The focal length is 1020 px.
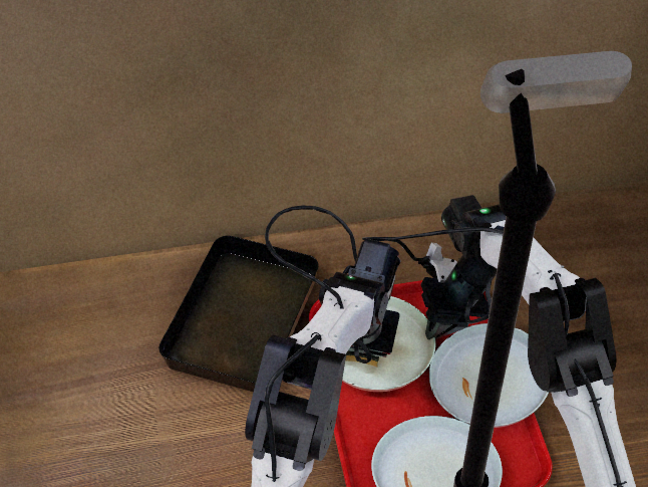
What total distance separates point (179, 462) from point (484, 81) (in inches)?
39.78

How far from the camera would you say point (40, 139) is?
5.038 feet

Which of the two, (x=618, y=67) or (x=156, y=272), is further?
(x=156, y=272)

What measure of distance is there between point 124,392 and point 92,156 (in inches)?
14.45

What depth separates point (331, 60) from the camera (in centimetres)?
153.2

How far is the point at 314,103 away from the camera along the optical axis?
158.6 centimetres

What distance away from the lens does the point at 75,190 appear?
162.3cm

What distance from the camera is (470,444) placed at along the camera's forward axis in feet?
2.817

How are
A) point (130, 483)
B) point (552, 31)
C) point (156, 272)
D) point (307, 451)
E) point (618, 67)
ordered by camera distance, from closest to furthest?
1. point (618, 67)
2. point (307, 451)
3. point (130, 483)
4. point (552, 31)
5. point (156, 272)

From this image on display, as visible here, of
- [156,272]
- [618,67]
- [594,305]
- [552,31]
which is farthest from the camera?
[156,272]

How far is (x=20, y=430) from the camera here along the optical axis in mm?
1517

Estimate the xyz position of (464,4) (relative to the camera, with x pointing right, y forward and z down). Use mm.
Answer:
(206, 1503, -349)

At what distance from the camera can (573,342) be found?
1.250m

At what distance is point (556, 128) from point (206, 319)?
668 mm

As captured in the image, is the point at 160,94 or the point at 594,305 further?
the point at 160,94

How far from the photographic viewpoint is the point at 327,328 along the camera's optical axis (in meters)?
1.210

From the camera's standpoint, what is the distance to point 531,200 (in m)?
0.632

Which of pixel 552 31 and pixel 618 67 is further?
pixel 552 31

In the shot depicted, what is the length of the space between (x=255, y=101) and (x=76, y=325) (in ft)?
1.527

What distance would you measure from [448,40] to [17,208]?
72.6 cm

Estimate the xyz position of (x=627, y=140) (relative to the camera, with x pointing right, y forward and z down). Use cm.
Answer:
(52.8, 177.9, -17.9)

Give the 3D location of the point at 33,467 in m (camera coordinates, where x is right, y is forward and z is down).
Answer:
(-0.424, 1.475, 0.326)

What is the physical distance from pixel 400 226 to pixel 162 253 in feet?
1.371
